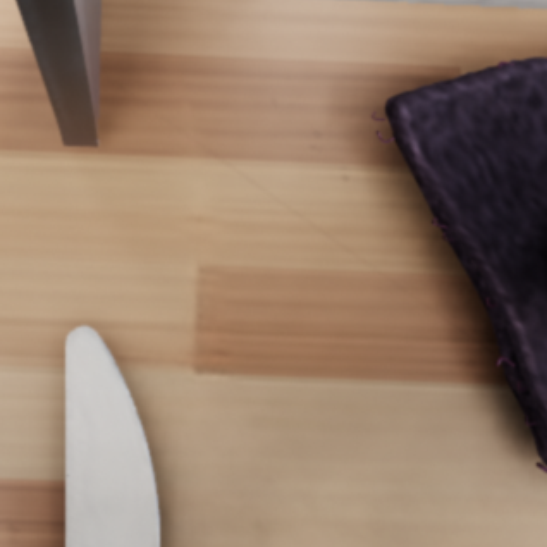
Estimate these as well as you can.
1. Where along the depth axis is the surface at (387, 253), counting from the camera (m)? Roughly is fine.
roughly 0.18 m
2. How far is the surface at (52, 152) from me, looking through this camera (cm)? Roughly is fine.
roughly 17 cm
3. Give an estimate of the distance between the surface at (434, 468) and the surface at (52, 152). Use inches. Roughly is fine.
roughly 5 in
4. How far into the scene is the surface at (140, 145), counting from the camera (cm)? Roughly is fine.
roughly 17 cm
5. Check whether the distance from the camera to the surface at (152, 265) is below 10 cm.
no
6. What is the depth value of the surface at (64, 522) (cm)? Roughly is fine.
roughly 16 cm
